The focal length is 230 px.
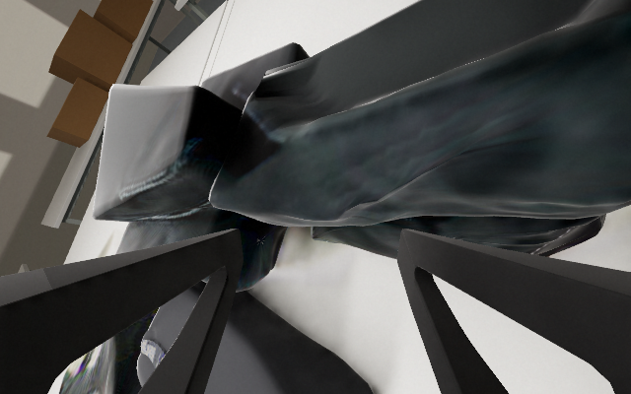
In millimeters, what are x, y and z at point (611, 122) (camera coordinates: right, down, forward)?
(85, -21, 67)

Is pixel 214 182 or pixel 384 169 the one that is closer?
pixel 384 169

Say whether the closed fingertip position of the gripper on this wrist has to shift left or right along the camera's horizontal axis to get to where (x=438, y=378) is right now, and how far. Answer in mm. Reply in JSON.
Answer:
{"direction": "right", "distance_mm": 30}

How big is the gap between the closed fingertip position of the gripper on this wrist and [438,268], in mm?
40

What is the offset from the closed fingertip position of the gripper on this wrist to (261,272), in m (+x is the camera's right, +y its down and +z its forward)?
(-0.066, 0.072, 0.192)

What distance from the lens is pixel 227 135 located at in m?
0.17

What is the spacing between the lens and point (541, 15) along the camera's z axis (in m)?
0.11

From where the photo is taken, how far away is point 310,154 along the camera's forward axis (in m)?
0.13

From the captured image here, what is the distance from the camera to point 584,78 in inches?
2.65

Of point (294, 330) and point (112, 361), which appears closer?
point (294, 330)

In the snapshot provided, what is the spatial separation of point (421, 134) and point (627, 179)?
0.206 feet

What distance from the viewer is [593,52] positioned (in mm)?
67

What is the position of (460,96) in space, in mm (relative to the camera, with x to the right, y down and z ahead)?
(54, -38, 88)

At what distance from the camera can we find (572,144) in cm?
7.2

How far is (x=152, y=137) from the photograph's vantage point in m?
0.18

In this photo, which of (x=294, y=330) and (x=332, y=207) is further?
(x=294, y=330)

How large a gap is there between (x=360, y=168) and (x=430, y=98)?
0.04 m

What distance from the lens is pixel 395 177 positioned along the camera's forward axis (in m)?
0.10

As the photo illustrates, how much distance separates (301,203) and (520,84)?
99 mm

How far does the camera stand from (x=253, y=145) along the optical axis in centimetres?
16.2

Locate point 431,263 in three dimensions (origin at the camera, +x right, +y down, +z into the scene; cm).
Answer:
(3.1, 1.8, 6.3)

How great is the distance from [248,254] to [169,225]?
0.11 meters

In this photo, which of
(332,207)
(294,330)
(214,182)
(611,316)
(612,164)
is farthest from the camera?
(294,330)

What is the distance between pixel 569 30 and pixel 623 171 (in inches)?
1.91

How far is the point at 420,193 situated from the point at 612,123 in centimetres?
6.9

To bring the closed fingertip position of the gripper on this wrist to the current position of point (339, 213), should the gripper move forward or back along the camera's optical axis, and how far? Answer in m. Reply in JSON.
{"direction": "forward", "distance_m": 0.032}

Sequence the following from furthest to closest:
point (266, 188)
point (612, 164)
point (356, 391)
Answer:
point (356, 391) → point (266, 188) → point (612, 164)
